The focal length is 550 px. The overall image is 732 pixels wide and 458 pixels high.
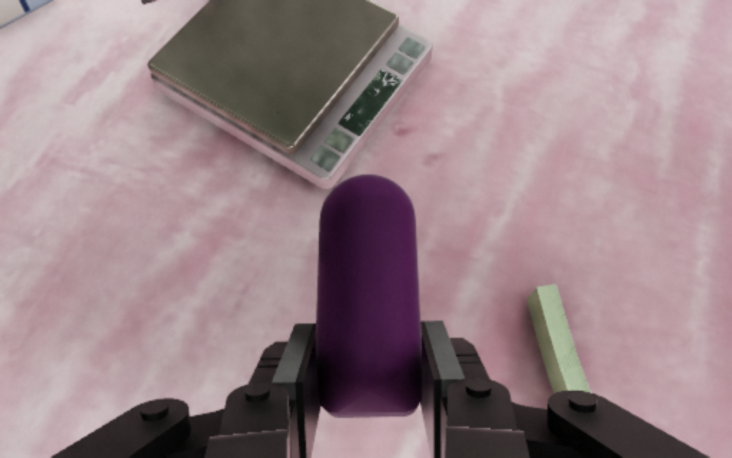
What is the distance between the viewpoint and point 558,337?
222mm

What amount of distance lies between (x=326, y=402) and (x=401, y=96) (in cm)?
19.1

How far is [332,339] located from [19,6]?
30.9cm

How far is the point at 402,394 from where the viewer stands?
0.133m

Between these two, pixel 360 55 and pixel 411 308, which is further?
pixel 360 55

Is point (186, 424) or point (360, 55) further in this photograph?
point (360, 55)

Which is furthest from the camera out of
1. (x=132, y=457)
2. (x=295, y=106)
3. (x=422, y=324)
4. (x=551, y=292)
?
(x=295, y=106)

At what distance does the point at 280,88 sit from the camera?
0.273 metres

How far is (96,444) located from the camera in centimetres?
9.3

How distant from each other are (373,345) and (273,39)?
21.1 cm

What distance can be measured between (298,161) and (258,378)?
15.4 cm

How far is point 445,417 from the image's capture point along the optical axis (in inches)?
4.33

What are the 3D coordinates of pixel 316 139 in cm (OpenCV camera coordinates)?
(-2.4, -4.4, 26.9)

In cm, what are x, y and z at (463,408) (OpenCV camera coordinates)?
(1.8, 3.3, 10.1)

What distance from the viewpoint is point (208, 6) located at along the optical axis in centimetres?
29.5

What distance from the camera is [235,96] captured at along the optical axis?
271 millimetres

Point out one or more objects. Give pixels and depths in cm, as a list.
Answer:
- purple block [385,246]: 13.2 cm
- kitchen scale [323,69]: 27.7 cm

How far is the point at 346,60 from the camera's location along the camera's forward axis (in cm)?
27.9
